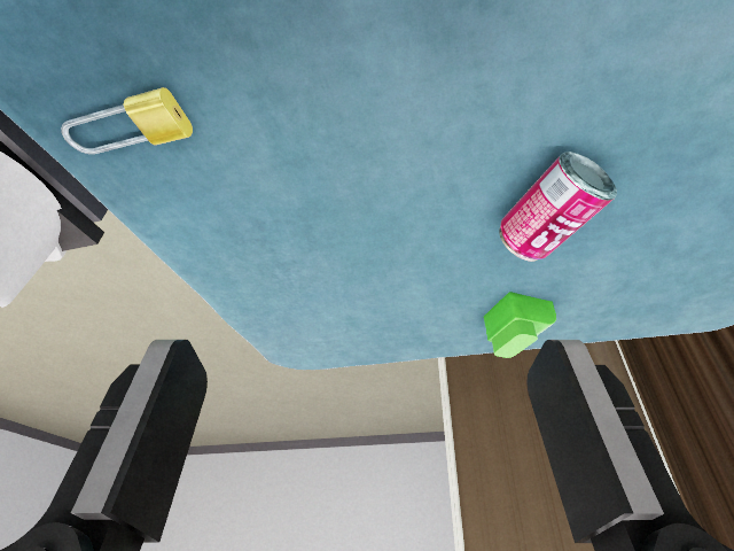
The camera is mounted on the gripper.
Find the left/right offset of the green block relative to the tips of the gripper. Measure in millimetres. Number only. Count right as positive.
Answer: +173
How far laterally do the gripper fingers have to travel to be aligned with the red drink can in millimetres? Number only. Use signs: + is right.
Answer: +153
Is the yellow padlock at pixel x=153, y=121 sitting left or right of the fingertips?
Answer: left
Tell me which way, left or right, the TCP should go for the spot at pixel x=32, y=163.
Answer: left
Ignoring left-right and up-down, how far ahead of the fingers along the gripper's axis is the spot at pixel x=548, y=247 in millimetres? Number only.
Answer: 197
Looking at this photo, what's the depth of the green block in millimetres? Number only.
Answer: 467
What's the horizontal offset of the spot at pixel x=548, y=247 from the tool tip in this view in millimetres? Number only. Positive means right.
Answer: +157
